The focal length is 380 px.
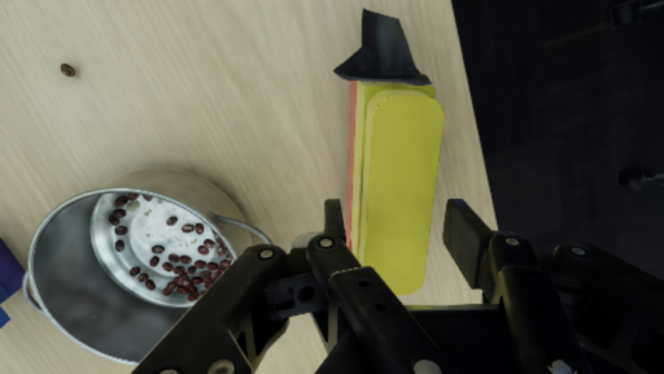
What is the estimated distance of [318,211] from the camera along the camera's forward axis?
267 millimetres

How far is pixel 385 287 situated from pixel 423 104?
8.2cm

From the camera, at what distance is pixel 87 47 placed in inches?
8.86

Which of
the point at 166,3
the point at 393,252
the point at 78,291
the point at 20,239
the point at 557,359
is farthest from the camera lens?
the point at 20,239

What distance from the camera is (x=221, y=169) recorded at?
0.254 metres

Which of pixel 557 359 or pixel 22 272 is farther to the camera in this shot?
pixel 22 272

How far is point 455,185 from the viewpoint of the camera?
0.863 feet

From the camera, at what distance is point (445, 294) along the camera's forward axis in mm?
295

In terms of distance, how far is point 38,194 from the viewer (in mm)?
256

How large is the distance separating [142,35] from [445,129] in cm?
19.5

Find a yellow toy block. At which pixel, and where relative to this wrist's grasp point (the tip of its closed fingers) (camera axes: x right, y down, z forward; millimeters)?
(384,88), offset (-4, -55, -7)

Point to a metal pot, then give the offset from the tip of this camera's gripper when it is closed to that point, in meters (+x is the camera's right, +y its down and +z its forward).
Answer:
(77, 287), offset (-0.192, 0.052, 0.076)

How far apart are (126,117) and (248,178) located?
84mm

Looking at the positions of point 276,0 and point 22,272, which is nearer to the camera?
point 276,0

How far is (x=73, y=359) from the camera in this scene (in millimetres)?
305

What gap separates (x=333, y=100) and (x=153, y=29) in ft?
0.373

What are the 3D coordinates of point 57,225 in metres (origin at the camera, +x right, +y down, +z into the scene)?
(-0.158, 0.022, 0.218)

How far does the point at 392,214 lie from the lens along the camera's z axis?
0.163m

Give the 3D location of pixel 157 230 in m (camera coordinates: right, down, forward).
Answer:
(-0.122, 0.030, 0.266)
